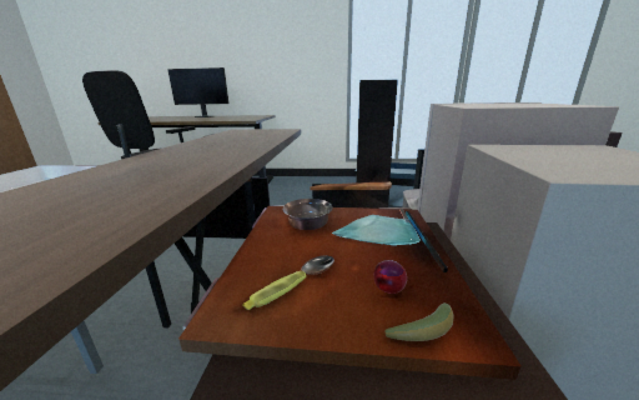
- Between the steel bowl @ (298, 214) and the spoon @ (327, 263), what's closest to the camera? Reply in plain English.
- That's the spoon.
- Figure out whether the pale green banana @ (436, 321) or the point at (293, 225) is nearer the camera. Reply in plain English.
- Closer: the pale green banana @ (436, 321)
- I want to know how far the light blue cloth @ (372, 224) is from the camera. Reply in plain English.
- About 0.536 m from the camera.
